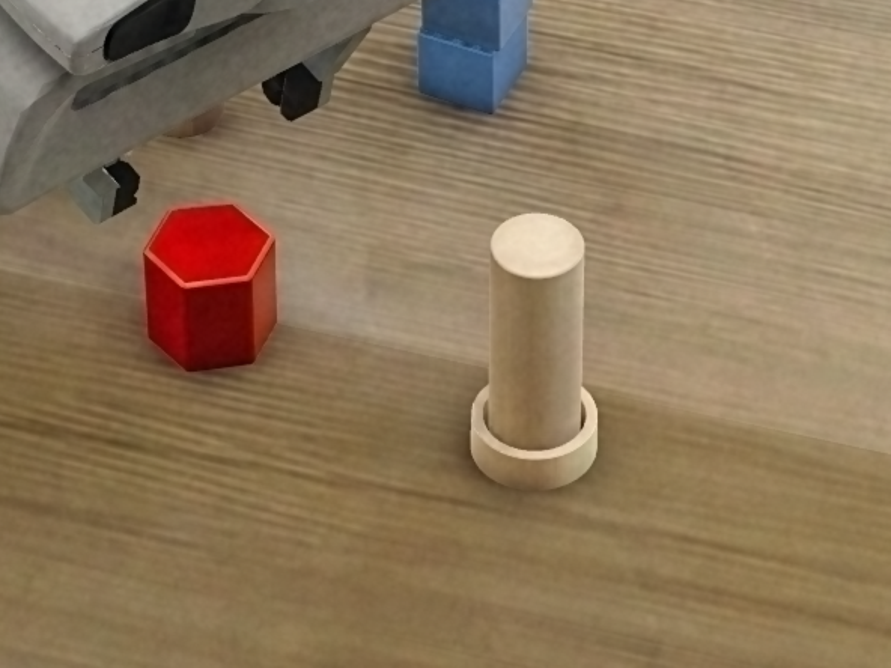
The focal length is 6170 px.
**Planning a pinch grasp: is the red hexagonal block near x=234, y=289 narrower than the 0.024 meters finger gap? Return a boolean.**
false

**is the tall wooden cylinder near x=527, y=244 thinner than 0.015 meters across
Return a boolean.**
false

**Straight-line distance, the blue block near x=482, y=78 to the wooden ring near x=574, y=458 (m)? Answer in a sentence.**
I get 0.2 meters.

